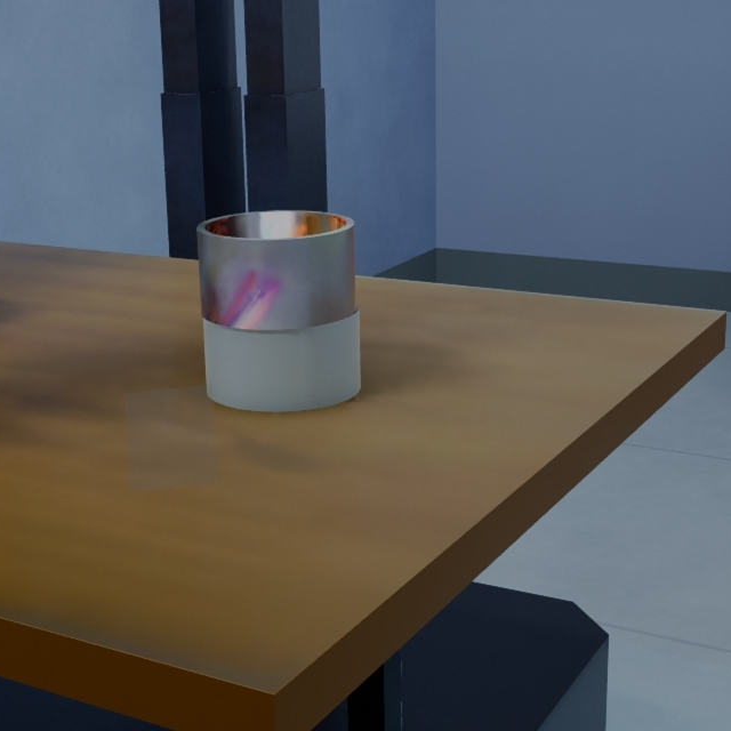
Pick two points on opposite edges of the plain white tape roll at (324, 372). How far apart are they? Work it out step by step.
Actual span ≈ 8.3 cm
Opposite edges: (205, 369), (359, 353)
Apparent span = √((359 - 205)² + (369 - 353)²) = 155 px
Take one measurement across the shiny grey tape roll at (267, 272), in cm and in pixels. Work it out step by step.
Actual span ≈ 8.2 cm
Opposite edges: (198, 274), (354, 266)
Apparent span = √((354 - 198)² + (274 - 266)²) = 156 px
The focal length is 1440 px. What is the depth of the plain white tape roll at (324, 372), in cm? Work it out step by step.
Depth = focal length × actual span / apparent span = 1440 × 8.3 / 155 = 77.1 cm
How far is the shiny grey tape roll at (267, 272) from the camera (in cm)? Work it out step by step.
Depth = focal length × actual span / apparent span = 1440 × 8.2 / 156 = 75.7 cm
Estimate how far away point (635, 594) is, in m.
2.265
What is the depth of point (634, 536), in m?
2.484
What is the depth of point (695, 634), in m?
2.129
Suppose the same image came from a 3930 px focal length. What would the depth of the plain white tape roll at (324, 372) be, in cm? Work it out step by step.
Depth = focal length × actual span / apparent span = 3930 × 8.3 / 155 = 210.4 cm
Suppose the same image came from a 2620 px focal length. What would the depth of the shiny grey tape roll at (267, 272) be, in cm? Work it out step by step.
Depth = focal length × actual span / apparent span = 2620 × 8.2 / 156 = 137.7 cm
